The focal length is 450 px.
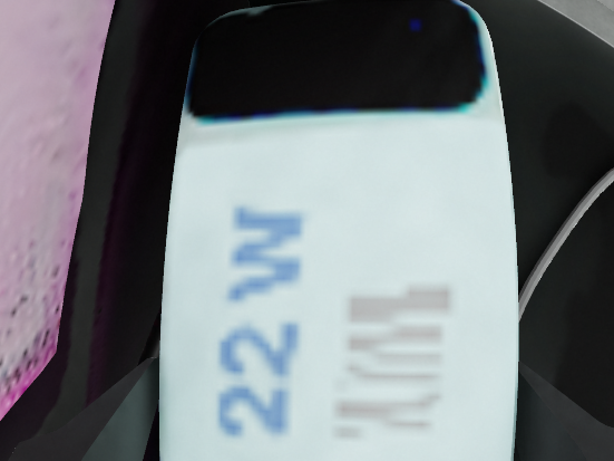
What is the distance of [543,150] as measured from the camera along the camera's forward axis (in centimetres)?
12.6

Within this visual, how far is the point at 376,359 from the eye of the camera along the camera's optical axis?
0.234 ft

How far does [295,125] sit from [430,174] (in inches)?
1.07

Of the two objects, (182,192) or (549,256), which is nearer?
(182,192)

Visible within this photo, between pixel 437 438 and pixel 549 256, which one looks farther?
pixel 549 256

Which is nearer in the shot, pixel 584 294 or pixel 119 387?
pixel 119 387

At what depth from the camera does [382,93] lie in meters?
0.082

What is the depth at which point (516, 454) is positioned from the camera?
0.112 m

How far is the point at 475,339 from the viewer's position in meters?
0.069

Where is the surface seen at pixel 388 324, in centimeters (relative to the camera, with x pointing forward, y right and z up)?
(7.2, 1.4, -1.6)

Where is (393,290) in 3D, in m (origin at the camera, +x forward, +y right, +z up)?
(0.074, 0.015, -0.010)

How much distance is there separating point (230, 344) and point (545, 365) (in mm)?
96

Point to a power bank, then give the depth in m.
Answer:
(406, 396), 0.069 m

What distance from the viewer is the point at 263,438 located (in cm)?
7.2

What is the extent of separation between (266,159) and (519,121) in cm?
9.0

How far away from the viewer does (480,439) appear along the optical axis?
0.065 metres

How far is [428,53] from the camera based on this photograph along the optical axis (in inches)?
3.25

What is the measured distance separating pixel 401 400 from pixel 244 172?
50mm
